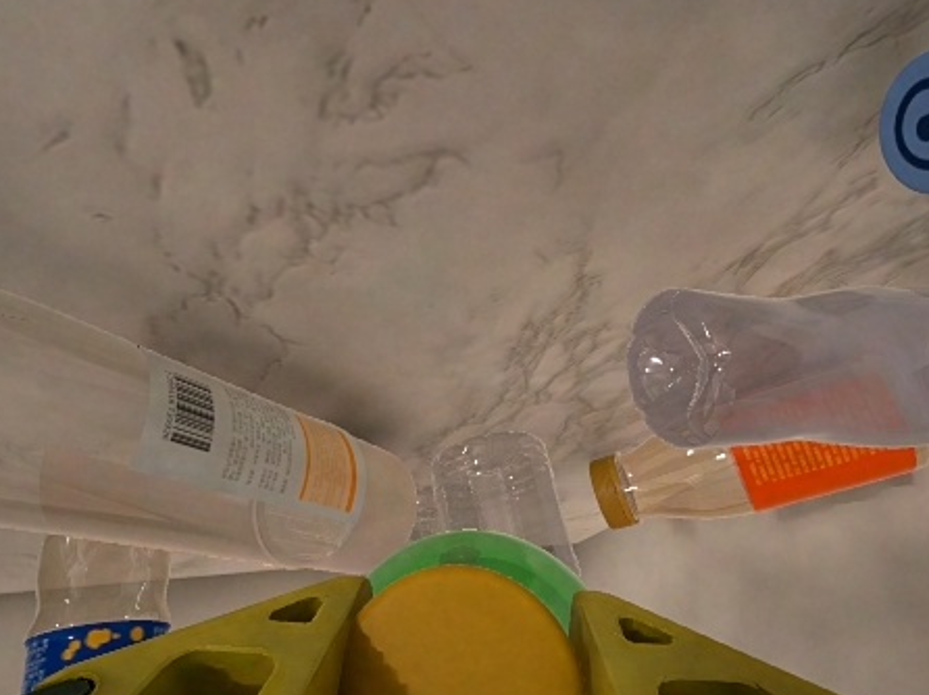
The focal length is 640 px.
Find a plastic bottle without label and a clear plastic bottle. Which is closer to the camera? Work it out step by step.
Plastic bottle without label: pixel (921, 346), depth: about 23.0 cm
Clear plastic bottle: pixel (138, 419), depth: about 16.9 cm
Compare the depths: 16.9 < 23.0
Answer: clear plastic bottle
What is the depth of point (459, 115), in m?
0.148
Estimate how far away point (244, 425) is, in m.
0.202
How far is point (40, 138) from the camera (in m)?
0.133
